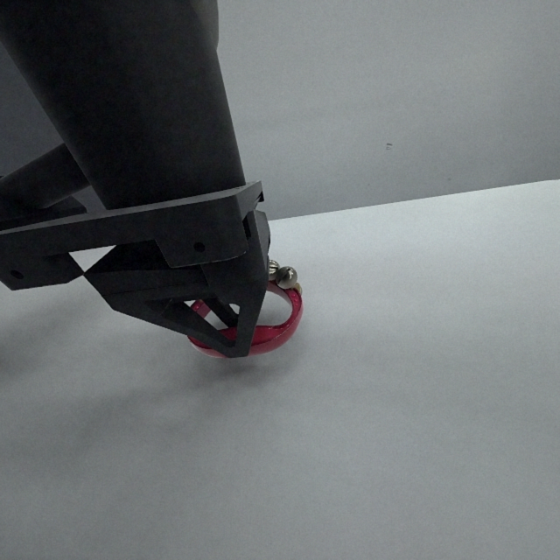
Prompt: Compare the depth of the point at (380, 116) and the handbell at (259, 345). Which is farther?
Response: point at (380, 116)

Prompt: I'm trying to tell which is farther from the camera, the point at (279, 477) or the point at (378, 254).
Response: point at (378, 254)

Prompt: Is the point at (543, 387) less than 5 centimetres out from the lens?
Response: No.

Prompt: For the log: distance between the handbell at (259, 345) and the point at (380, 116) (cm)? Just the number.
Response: 105.9

